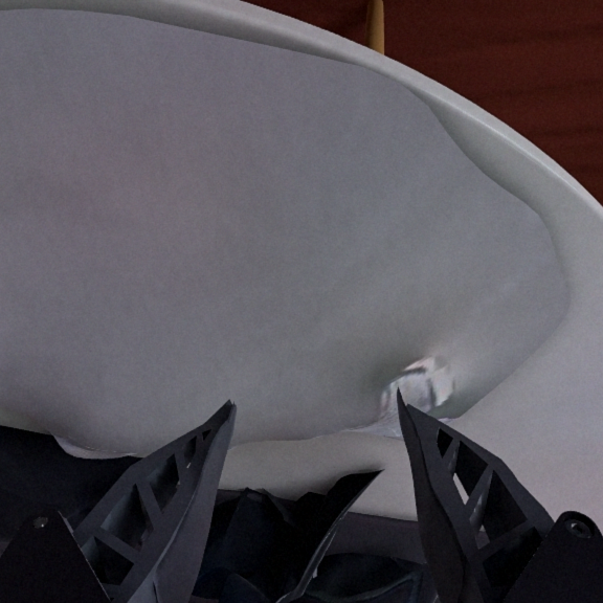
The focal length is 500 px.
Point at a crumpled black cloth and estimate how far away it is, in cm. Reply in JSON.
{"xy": [274, 562], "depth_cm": 39.6}
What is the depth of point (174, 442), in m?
0.146
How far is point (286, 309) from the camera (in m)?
0.232
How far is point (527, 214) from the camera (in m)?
0.212
